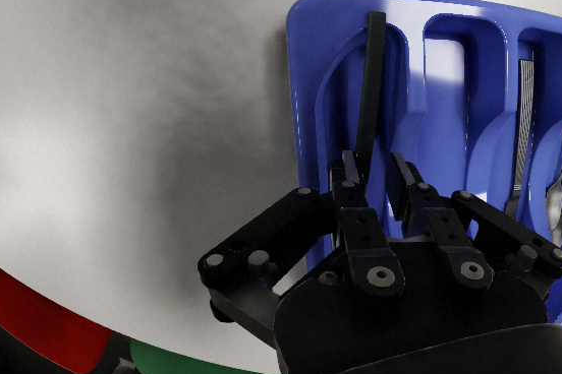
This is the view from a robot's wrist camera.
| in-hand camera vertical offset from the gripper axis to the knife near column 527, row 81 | up by 5.0 cm |
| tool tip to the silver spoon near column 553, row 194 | 20.6 cm |
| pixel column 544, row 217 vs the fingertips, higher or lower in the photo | lower |
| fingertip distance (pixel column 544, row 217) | 18.7 cm |
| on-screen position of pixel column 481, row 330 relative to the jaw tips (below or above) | below |
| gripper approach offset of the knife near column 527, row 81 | 5.6 cm |
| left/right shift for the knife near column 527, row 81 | right by 13.8 cm |
